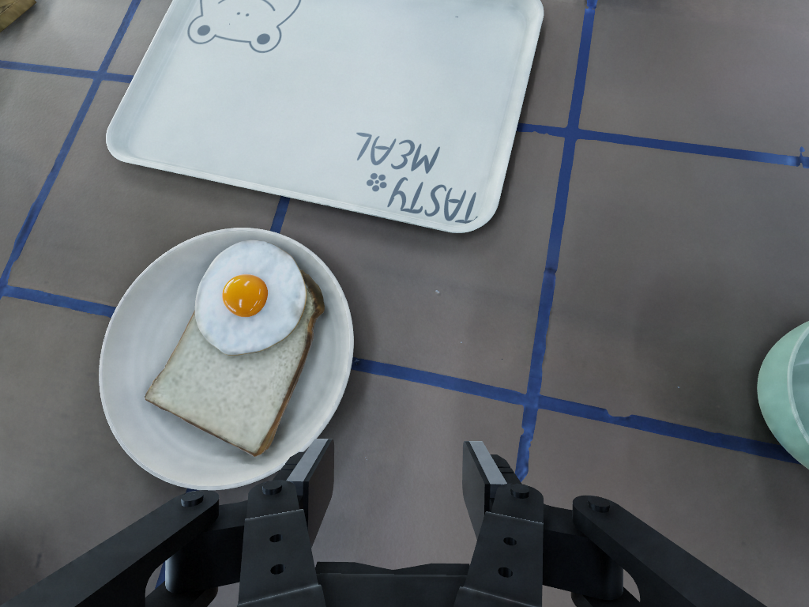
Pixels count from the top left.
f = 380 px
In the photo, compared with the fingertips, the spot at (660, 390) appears higher.
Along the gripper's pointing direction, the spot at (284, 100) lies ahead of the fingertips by 23 cm.
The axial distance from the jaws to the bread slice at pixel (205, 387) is 15 cm.
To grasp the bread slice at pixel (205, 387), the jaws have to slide left.
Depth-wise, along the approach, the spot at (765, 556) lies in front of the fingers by 11 cm.
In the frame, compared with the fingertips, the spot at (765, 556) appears lower.
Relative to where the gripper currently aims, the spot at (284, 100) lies 11 cm left and 26 cm up.
